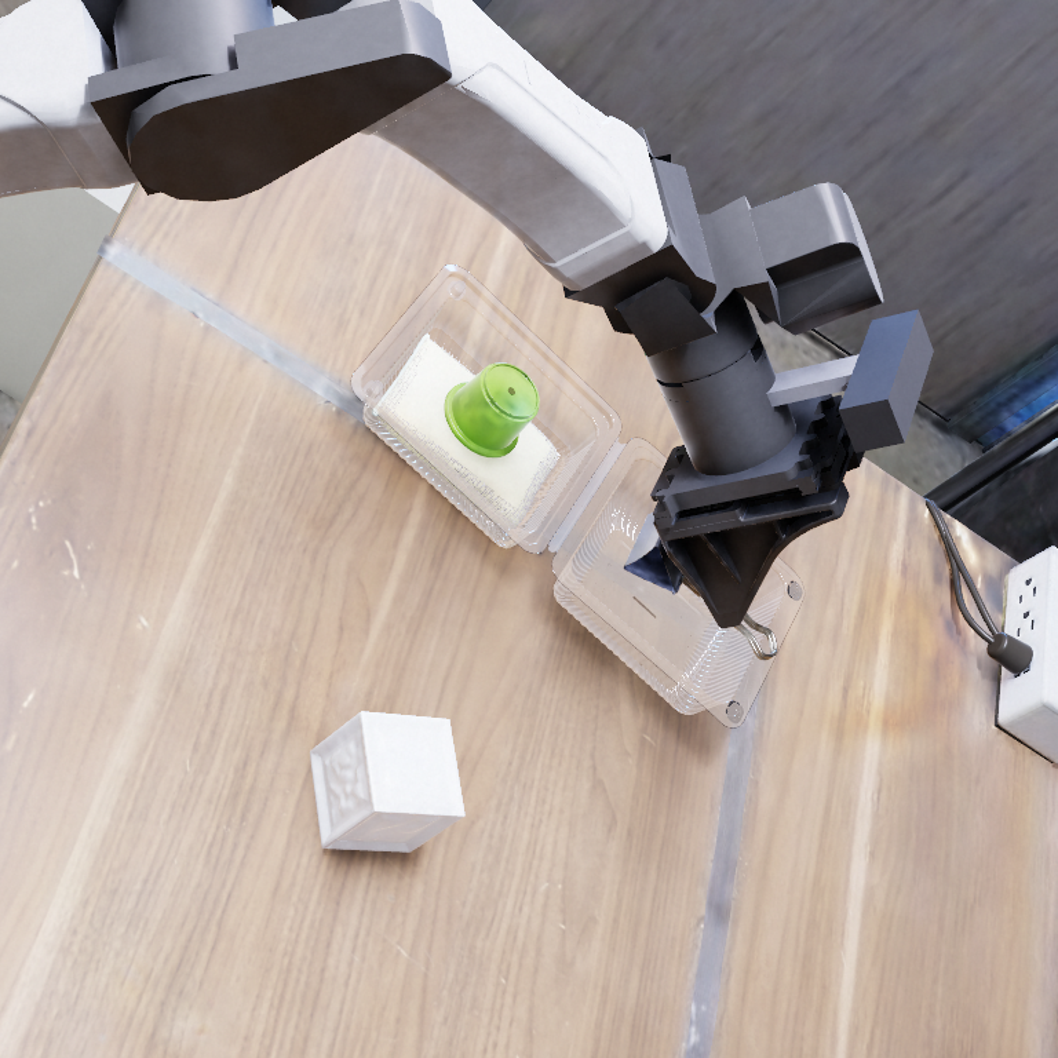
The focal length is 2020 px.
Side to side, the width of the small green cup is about 5.5 cm.
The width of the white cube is 7.4 cm.
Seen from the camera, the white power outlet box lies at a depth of 138.9 cm.
